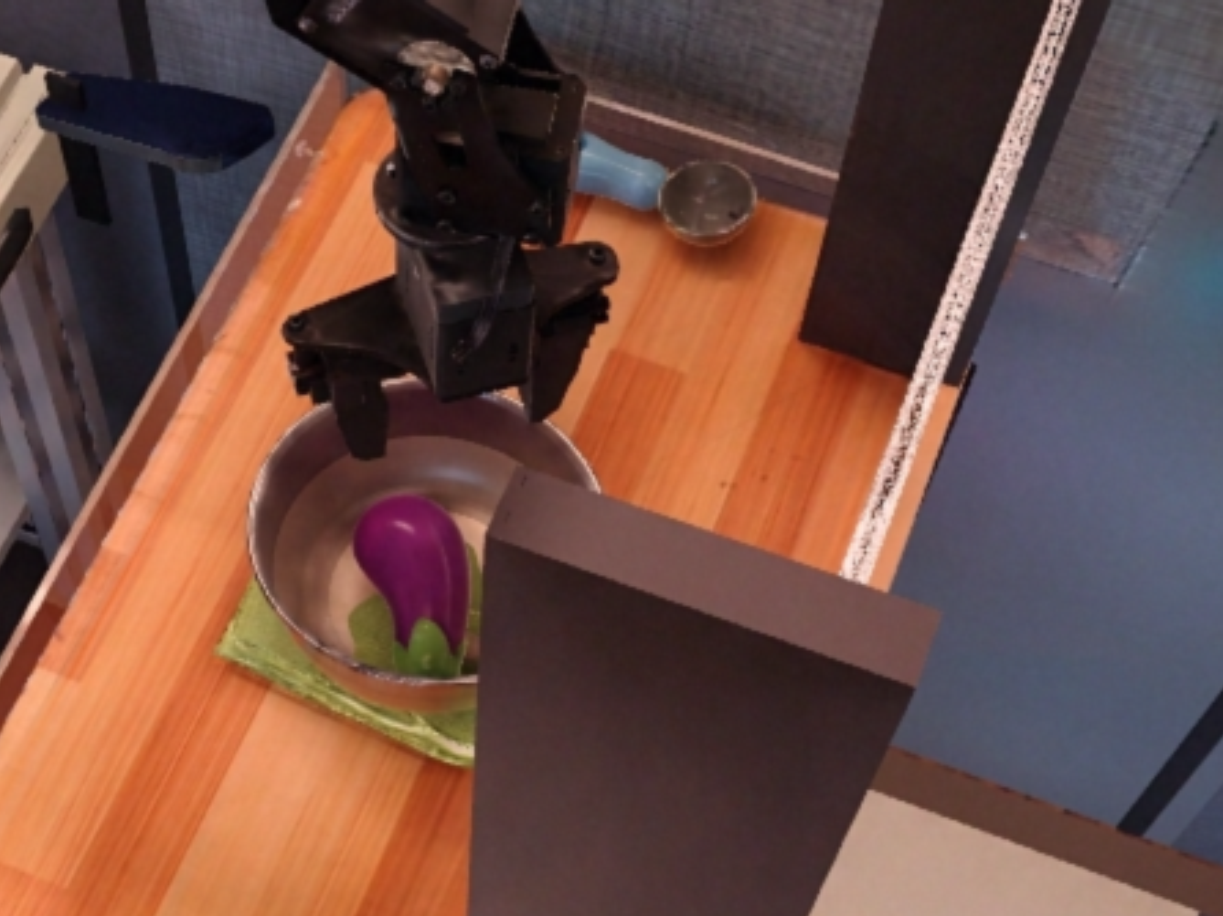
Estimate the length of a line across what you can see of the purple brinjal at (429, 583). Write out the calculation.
Physical size ~ 3.1 cm
Edges: (385, 600), (471, 569)
Size in pixels = sqrt((471 - 385)**2 + (600 - 569)**2) = 91 px
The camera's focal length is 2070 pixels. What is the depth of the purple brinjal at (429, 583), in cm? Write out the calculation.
Depth = focal length * physical size / size in pixels = 2070 * 3.1 / 91 = 70.5 cm
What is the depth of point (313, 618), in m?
0.714
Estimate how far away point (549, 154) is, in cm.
53.4
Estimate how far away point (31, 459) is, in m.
1.094
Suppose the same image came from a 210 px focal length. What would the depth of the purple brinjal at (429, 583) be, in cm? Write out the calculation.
Depth = focal length * physical size / size in pixels = 210 * 3.1 / 91 = 7.2 cm
